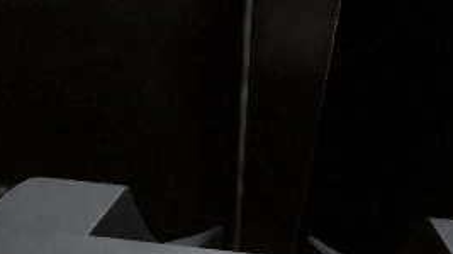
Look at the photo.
Operator: Give the two-axis move, ignoring depth, that centers the gripper on pixel column 355, row 246. (in inches)
Robot: Move the gripper 2.1 inches to the right and 0.8 inches down.
Operator: What is the full left/right, up/down, forward/back move of the jaws toward pixel column 428, row 43, in inches?
Robot: Move 2.5 inches to the right, 4.0 inches up and 0.6 inches forward.
Operator: 1.2 inches forward along the gripper axis — would that still leave it short of pixel column 355, row 246?
Robot: nope
